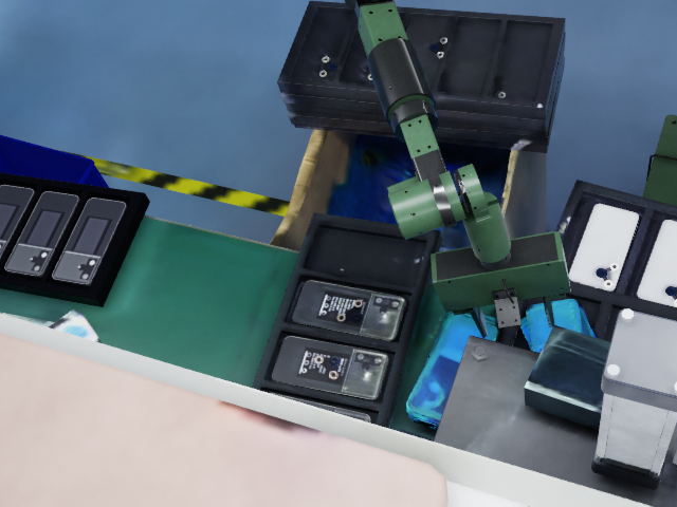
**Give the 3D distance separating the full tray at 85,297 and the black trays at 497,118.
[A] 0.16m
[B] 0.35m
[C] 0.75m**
C

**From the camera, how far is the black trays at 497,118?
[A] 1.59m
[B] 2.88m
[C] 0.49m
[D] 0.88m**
A

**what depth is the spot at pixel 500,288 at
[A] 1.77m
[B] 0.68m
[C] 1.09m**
C

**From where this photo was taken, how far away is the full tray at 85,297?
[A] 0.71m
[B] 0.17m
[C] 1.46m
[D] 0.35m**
C

